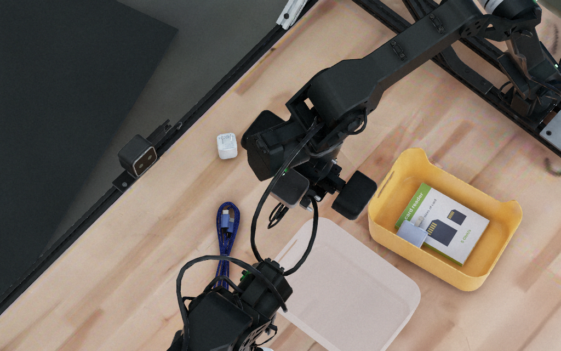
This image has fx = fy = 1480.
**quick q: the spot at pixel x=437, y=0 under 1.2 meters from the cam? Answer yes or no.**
no

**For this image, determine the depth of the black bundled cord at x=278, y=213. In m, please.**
about 2.01 meters

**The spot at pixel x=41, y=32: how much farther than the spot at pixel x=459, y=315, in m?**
about 1.13 meters

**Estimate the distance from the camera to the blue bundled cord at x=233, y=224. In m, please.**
about 2.15 meters

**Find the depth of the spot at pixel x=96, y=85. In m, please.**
about 3.17 meters

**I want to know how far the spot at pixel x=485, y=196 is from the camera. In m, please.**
about 2.12 meters

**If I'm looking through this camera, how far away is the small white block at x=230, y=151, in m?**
about 2.17 meters

